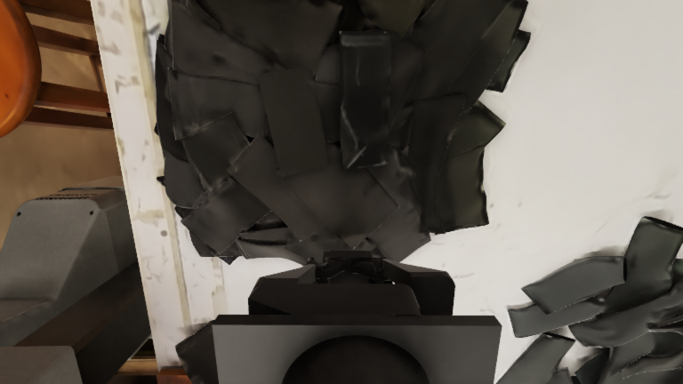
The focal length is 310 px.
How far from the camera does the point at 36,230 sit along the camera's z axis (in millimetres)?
746

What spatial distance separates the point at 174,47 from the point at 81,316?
2.021 ft

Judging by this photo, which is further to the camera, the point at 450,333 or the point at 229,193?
the point at 229,193

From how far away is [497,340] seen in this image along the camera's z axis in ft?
0.359

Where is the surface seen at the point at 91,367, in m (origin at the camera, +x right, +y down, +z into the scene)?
(-0.444, 0.312, 0.546)

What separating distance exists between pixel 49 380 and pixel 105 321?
0.142 metres

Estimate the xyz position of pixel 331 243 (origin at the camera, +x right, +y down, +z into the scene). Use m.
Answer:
(-0.011, 0.053, 0.321)

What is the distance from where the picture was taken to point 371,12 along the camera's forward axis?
0.827 feet

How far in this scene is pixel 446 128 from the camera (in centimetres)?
30.6

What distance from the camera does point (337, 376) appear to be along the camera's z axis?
0.093 metres

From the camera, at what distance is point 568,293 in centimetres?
36.3

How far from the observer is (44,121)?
69.9 cm

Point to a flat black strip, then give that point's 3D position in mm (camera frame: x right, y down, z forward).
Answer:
(298,115), at (-37, -65, 261)

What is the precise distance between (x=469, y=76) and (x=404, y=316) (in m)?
0.269

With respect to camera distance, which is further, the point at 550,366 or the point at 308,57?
the point at 550,366

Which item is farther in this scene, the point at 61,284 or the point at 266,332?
the point at 61,284

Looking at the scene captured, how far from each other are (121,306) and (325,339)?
713 millimetres

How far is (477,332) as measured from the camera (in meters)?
0.109

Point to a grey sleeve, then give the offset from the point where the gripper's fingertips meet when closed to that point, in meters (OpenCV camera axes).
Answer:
(557, 284), offset (0.252, 0.056, 0.152)
